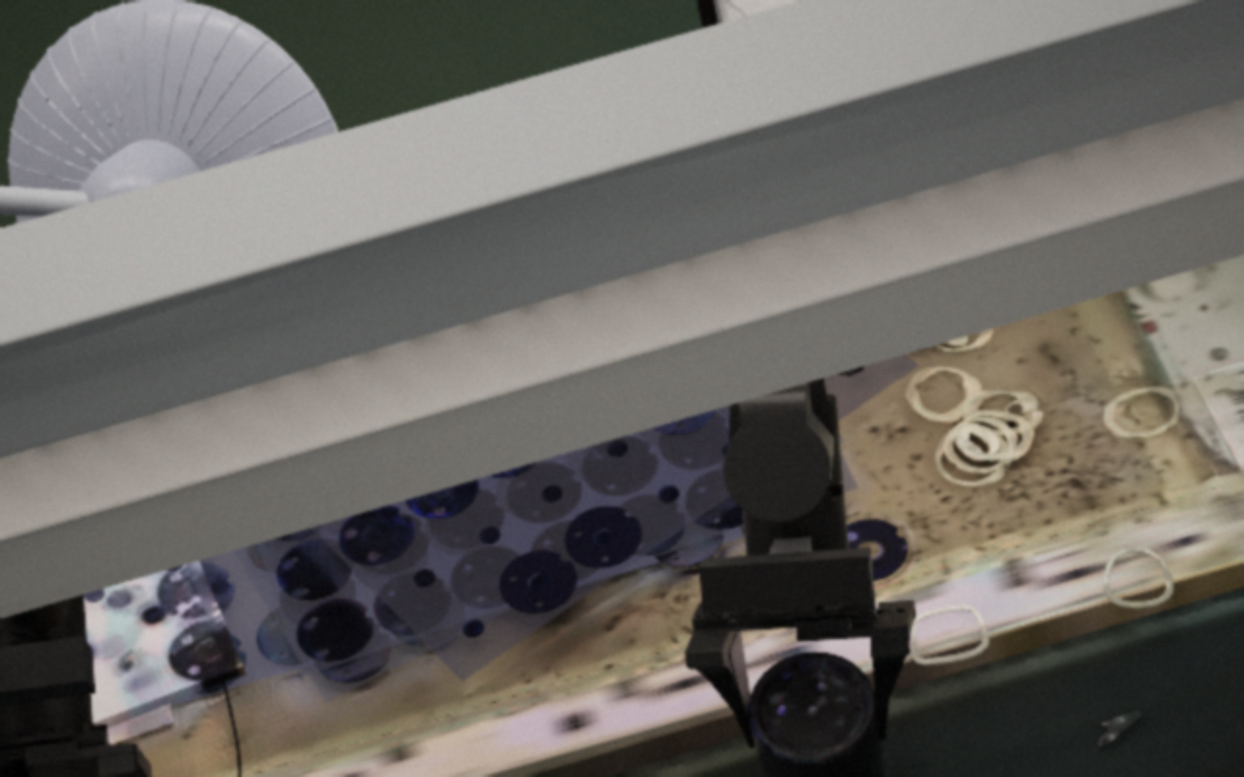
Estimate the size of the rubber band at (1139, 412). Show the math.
Actual span ≈ 4.7 cm
Opposite edges: (1104, 412), (1179, 412)
Span in the image = 1179 − 1104 = 75 px
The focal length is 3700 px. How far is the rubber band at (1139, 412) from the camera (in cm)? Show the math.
Depth = focal length × actual span / span in the image = 3700 × 4.7 / 75 = 231.9 cm
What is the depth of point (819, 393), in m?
1.986
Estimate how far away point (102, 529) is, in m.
0.898
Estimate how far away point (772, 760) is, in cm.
208.2
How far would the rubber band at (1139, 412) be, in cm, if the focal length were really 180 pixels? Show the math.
Depth = focal length × actual span / span in the image = 180 × 4.7 / 75 = 11.3 cm
